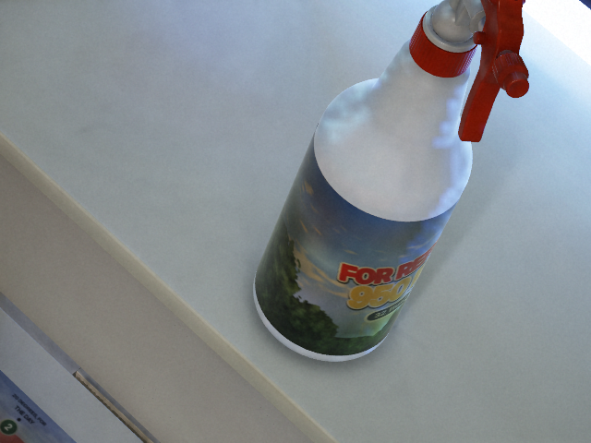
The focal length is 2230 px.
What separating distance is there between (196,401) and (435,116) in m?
0.315

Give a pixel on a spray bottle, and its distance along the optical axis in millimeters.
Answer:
(328, 242), 1198 millimeters

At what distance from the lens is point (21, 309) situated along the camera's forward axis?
57.27 inches

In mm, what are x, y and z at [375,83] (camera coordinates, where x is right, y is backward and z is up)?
(41, -1160, 72)

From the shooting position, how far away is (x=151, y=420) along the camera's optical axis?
1417mm

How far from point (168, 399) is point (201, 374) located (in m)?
0.050

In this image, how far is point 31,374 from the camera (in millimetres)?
1429

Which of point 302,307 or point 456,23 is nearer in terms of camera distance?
point 456,23

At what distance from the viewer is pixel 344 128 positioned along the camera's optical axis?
1164mm

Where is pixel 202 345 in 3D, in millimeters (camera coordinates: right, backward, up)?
(-55, -1332, -74)

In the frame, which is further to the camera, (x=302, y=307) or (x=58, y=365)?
(x=58, y=365)

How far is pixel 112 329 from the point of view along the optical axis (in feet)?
4.565

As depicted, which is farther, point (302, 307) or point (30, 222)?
point (30, 222)

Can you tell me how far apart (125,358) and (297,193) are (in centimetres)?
24.0

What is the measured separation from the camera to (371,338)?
50.01 inches

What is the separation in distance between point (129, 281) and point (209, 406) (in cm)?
9.2

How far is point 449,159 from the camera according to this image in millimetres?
1163

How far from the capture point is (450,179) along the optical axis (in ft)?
3.829
